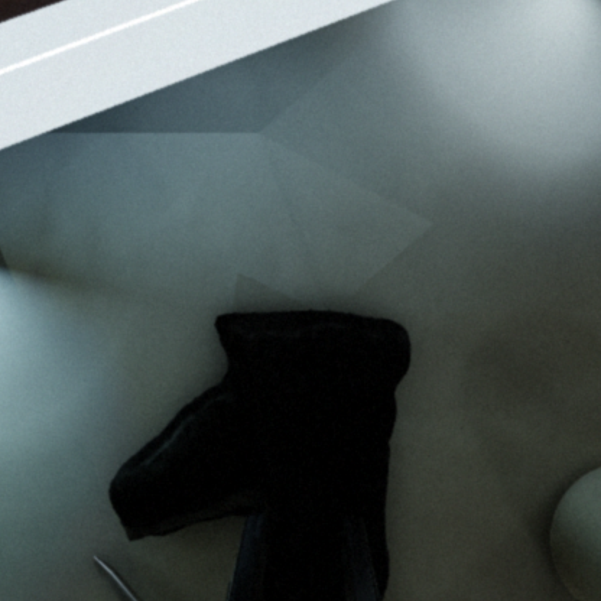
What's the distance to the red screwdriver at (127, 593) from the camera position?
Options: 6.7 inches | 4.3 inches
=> 4.3 inches
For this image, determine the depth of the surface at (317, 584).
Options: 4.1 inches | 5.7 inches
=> 4.1 inches
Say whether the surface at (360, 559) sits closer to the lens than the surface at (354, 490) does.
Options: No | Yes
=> Yes
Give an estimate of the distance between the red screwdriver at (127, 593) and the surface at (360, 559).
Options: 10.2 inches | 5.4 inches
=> 5.4 inches
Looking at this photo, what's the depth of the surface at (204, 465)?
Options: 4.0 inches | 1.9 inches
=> 4.0 inches
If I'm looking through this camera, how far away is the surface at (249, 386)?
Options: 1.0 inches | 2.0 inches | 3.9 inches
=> 3.9 inches
